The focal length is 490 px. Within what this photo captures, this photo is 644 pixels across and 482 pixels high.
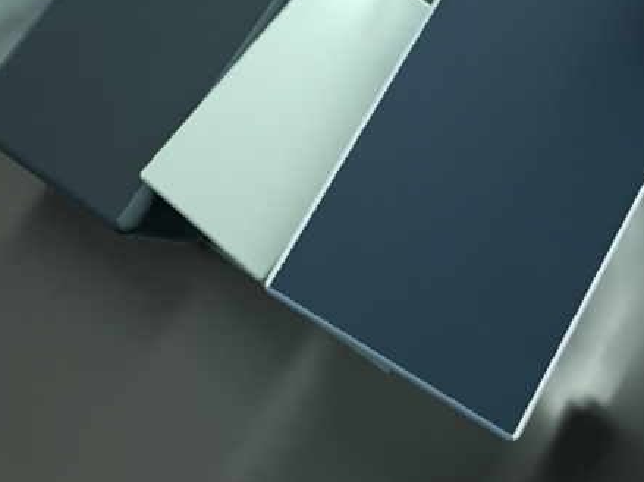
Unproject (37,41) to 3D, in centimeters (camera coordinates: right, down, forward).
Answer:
(-5.7, -4.1, 10.4)

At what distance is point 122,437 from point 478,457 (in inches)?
3.29

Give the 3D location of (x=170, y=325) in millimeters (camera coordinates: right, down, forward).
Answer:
(-36, 20, 128)

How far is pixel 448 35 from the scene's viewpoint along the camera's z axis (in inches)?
2.44

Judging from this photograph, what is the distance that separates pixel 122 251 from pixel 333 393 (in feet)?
0.210

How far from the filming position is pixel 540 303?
0.058 m

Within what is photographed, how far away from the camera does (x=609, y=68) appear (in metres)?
0.057

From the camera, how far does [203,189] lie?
92mm

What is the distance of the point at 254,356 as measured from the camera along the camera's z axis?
124 millimetres

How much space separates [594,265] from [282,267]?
39mm

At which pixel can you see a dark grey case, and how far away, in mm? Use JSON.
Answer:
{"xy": [106, 119], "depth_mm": 99}

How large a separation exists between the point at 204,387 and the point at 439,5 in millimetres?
101

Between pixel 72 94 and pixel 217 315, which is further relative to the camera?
pixel 217 315

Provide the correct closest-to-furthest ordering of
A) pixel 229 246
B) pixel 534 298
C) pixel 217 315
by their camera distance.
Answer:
1. pixel 534 298
2. pixel 229 246
3. pixel 217 315

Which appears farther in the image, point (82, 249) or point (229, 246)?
point (82, 249)

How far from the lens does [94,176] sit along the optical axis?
9.9 cm

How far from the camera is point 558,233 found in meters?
0.058

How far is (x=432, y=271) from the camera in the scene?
6.0 cm
